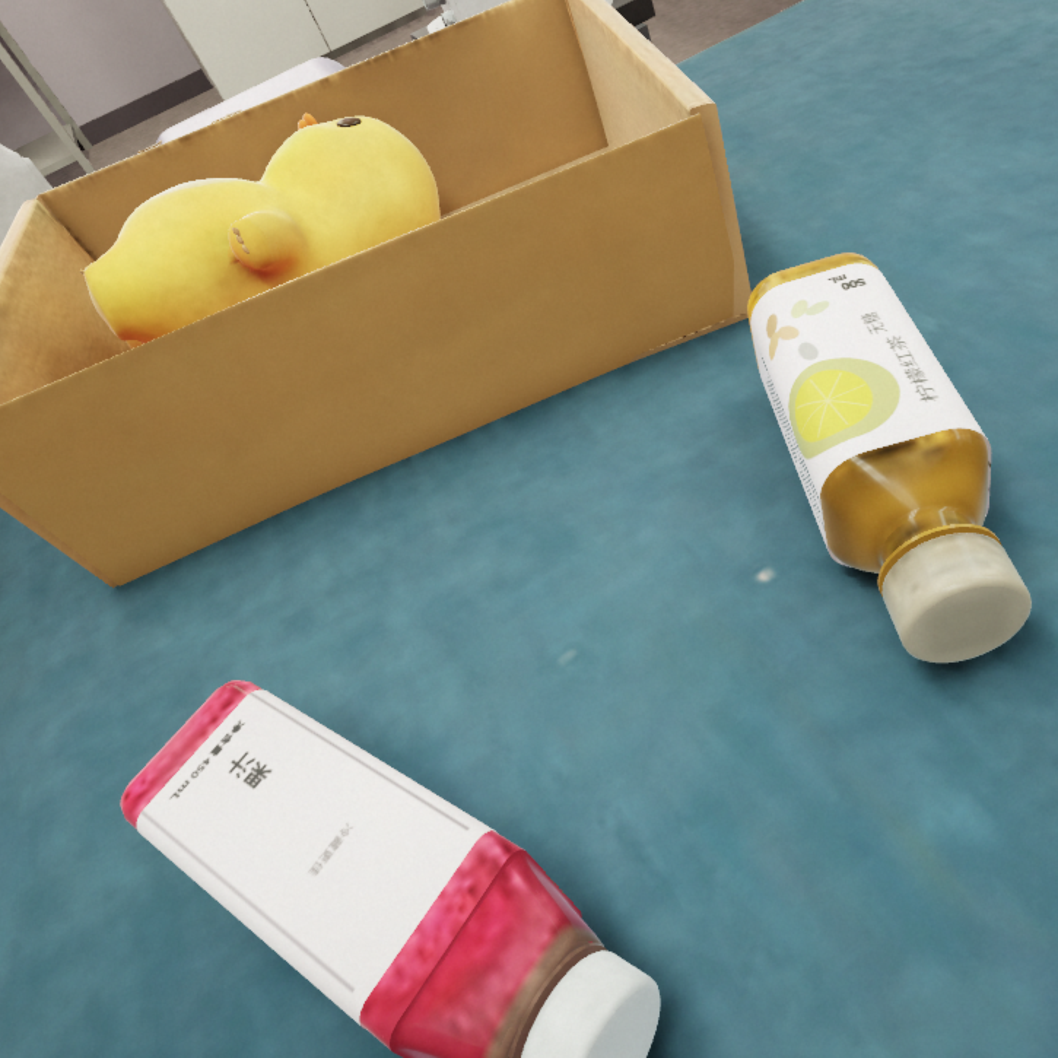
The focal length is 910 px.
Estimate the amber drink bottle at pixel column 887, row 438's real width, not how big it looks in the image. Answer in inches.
2.5 in
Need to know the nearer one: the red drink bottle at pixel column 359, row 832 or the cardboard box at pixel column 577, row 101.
the red drink bottle
